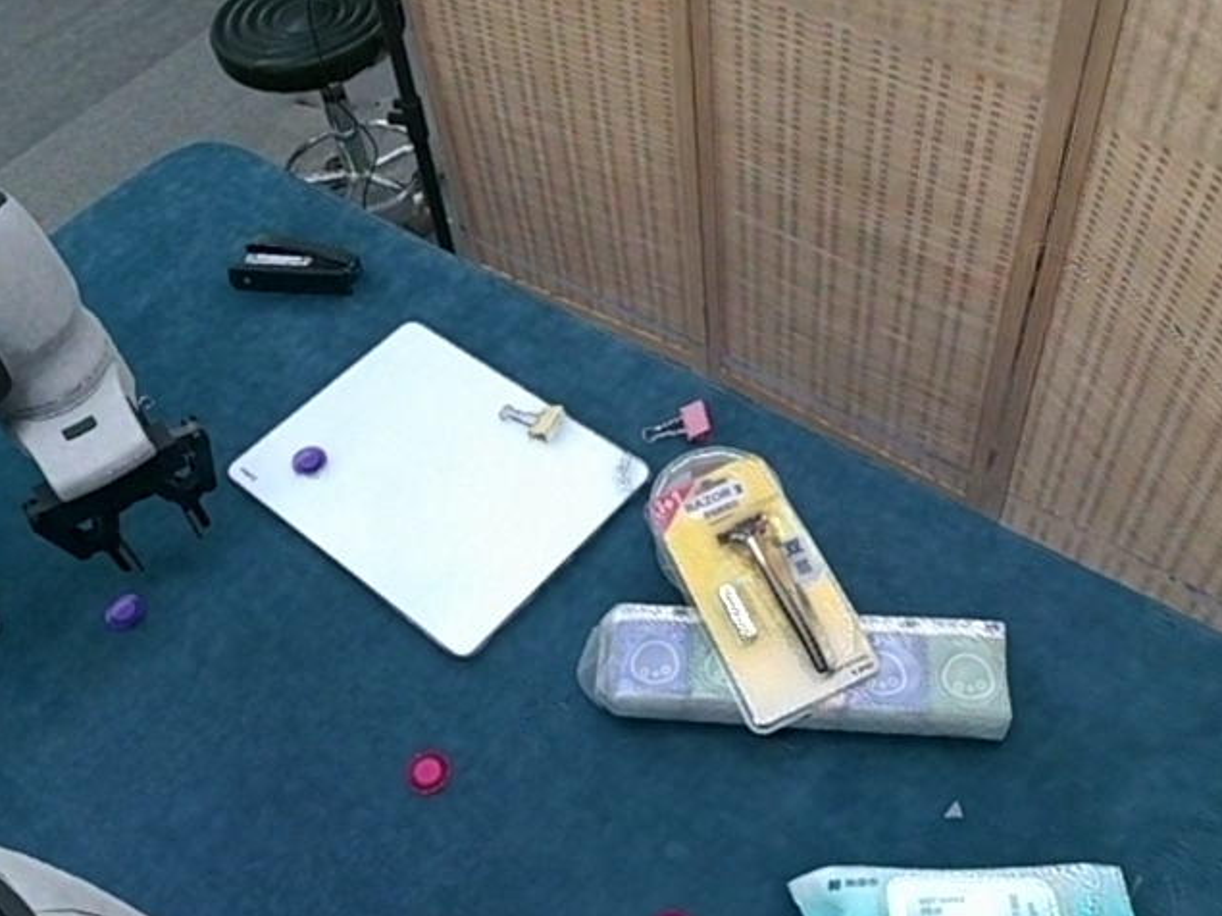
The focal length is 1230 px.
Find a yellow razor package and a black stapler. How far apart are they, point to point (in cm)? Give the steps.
Yellow razor package: pixel (764, 587), depth ≈ 84.5 cm
Black stapler: pixel (320, 264), depth ≈ 117.1 cm
Difference in the image plane ≈ 48.1 cm
Depth difference = 117.1 - 84.5 = 32.6 cm
Distance = √(difference in the image plane² + depth difference²) = √(48.1² + 32.6²) = 58.1 cm
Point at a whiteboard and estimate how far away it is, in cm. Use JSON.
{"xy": [428, 553], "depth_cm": 97.3}
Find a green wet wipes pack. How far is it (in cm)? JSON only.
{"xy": [1078, 913], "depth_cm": 72.9}
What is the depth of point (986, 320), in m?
1.515
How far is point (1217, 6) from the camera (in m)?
1.025
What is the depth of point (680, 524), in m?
0.881
